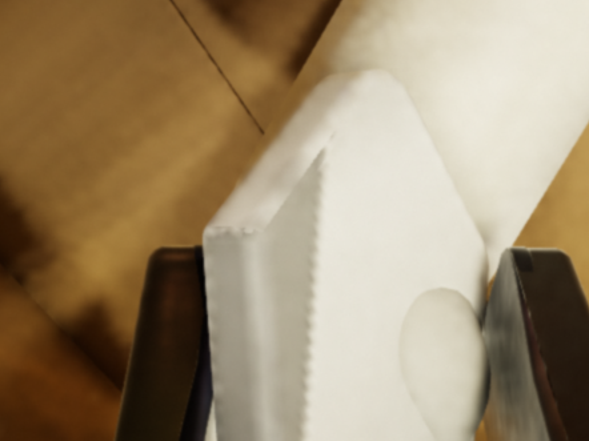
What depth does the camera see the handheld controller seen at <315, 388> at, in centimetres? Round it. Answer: about 7 centimetres
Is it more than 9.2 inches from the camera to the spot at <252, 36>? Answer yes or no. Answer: no
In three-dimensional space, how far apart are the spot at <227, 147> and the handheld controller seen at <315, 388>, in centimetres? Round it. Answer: about 12 centimetres
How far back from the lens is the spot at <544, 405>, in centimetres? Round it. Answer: about 7 centimetres
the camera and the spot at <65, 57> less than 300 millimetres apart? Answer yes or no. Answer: yes
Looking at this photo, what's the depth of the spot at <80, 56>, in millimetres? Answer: about 175 millimetres
